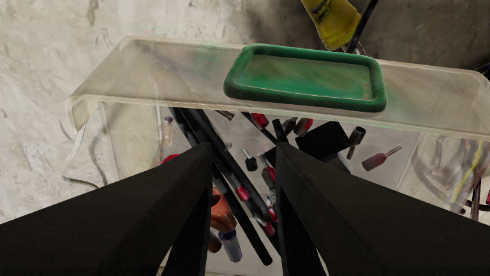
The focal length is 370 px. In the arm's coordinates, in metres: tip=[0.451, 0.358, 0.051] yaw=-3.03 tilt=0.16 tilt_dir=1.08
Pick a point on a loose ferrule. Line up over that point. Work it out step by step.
Loose ferrule: pixel (267, 178)
Spot straight below the gripper: (251, 107)
Error right in the picture ≈ 0.007 m
Error up in the picture ≈ -0.030 m
Picture right, in the arm's axes = (cos(yaw), sin(yaw)) = (cos(-3.03), sin(-3.03)) = (-0.994, -0.111)
Picture up, in the arm's axes = (-sin(yaw), cos(yaw)) = (0.111, -0.994)
Move = error right × picture right + error up × picture up = 0.007 × (-0.994, -0.111) + (-0.030) × (0.111, -0.994) = (-0.010, 0.029) m
Goal = tip + move = (0.451, 0.358) + (-0.010, 0.029) = (0.441, 0.387) m
Length of the move = √((-0.010)² + 0.029²) = 0.031 m
Lined up already (within 0.02 m)? 0.031 ≥ 0.02, so no
